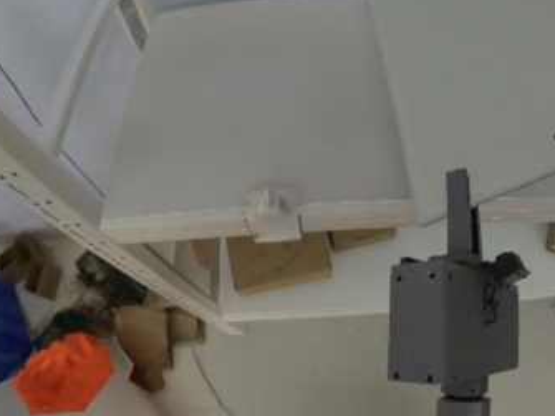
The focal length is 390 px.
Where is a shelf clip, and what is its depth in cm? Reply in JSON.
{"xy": [265, 221], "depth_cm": 39.3}
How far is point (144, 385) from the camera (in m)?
1.183
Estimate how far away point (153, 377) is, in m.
1.195
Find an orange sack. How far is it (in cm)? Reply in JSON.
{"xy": [60, 365], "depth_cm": 96.4}
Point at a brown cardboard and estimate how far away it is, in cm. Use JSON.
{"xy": [146, 330], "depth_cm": 121.5}
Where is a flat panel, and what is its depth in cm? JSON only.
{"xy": [496, 47], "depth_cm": 31.5}
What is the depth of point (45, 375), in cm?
94.3
